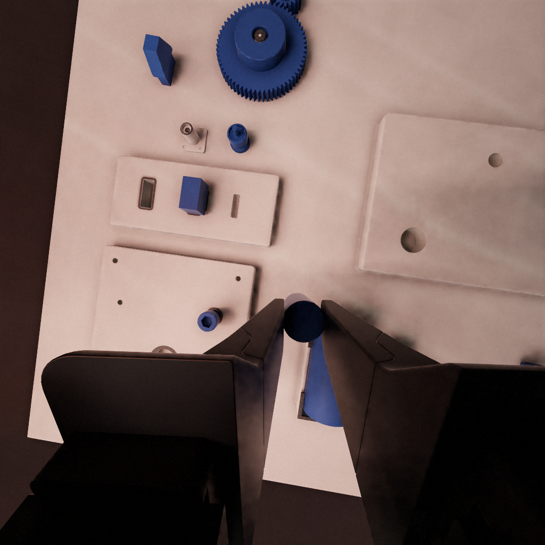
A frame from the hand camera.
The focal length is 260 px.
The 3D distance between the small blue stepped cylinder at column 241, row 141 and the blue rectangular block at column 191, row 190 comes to 4.8 cm.
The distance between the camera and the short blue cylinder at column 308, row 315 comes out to 9.8 cm.
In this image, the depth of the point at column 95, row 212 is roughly 19.6 cm.
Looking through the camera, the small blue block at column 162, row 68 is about 17.4 cm away.
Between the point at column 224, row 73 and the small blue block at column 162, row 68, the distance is 4.1 cm.
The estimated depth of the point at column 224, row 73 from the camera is 18.0 cm.
